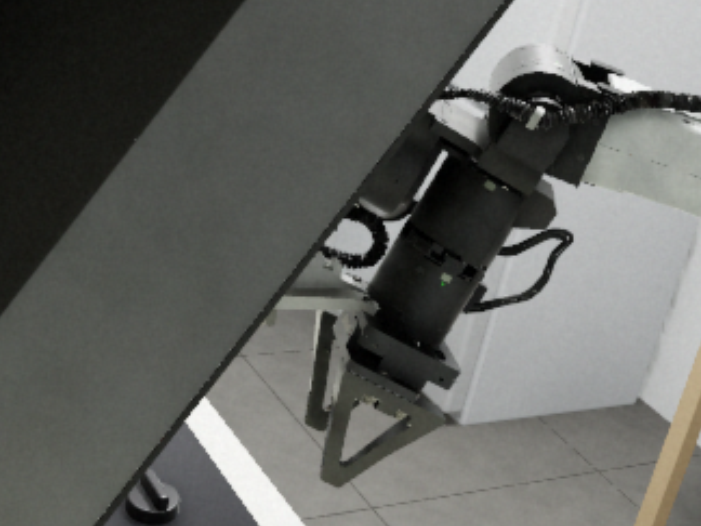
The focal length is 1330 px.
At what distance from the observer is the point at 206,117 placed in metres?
0.403

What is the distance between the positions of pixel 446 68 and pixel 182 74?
9.4 centimetres

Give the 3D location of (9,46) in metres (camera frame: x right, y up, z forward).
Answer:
(-0.121, 0.077, 0.475)

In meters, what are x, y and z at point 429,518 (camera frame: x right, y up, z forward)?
(0.157, -0.508, 2.643)

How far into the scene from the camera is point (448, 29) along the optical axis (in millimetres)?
433

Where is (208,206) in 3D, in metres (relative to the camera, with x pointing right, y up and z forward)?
(-0.044, 0.018, 0.418)

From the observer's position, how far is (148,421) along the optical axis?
44.6cm

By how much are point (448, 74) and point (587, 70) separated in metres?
0.356

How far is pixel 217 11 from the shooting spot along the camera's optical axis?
0.398m

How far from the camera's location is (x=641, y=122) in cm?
73.5

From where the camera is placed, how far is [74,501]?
0.446 m

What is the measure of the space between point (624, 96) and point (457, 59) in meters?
0.305

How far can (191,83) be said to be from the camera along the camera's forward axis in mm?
395

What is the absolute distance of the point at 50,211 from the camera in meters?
0.407

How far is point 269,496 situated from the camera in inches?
46.71
